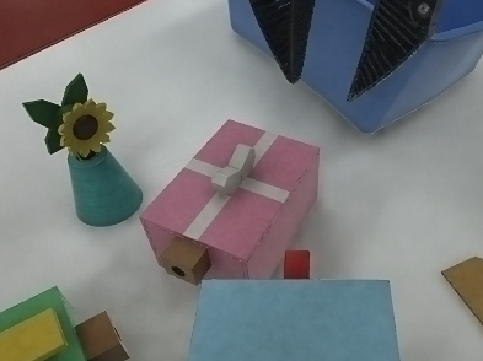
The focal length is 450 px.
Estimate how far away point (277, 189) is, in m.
0.289
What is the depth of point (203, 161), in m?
0.306
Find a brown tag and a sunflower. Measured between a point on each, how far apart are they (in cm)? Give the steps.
Brown tag: at (465, 280), depth ≈ 30.5 cm
Sunflower: at (69, 118), depth ≈ 27.0 cm
Difference across the image ≈ 26.8 cm
Depth difference = 30.5 − 27.0 = 3.5 cm
Distance = √(difference across the image² + depth difference²) = √(26.8² + 3.5²) = 27.0 cm
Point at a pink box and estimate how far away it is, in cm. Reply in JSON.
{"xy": [210, 204], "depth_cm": 28.0}
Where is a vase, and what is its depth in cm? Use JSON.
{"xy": [105, 198], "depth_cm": 32.2}
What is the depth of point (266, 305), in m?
0.183
